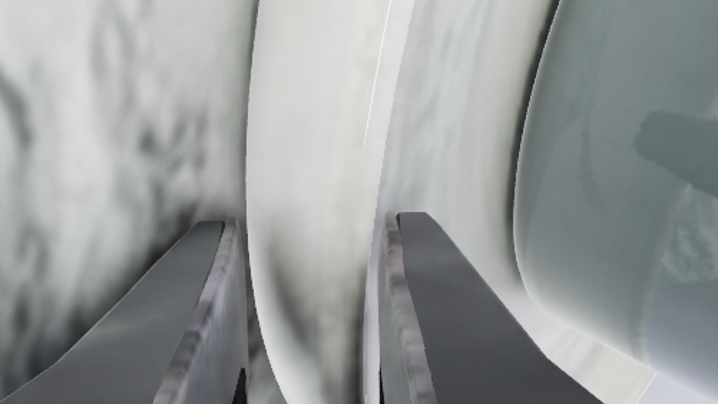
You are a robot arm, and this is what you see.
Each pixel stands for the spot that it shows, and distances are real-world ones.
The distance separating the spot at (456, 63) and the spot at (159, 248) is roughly 0.038 metres.
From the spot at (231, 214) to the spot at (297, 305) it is 0.013 metres.
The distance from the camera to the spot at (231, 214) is 0.103 metres.
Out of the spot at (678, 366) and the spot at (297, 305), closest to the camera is the spot at (297, 305).
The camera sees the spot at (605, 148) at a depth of 0.122 metres.
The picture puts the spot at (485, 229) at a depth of 0.138 metres.
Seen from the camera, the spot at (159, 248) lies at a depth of 0.095 metres.
